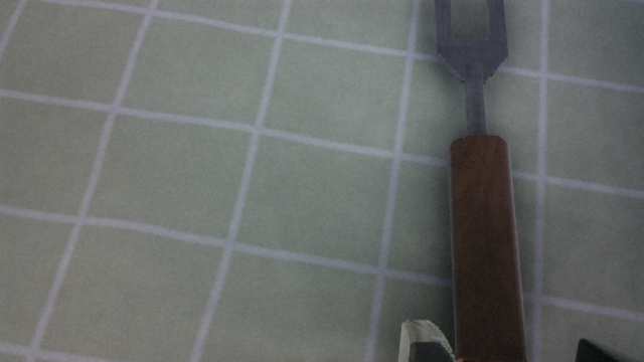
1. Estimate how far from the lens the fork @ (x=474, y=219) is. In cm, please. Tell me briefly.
Depth: 13.3 centimeters.
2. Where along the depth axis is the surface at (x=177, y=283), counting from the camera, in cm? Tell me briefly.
Around 14.2 centimeters.
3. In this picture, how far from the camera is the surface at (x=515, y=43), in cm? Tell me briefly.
The surface at (x=515, y=43) sits about 17.2 centimeters away.
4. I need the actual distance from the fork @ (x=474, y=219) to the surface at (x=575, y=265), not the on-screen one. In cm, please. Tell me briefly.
That's roughly 4.0 centimeters.
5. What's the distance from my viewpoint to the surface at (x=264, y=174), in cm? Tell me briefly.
Looks like 15.4 centimeters.
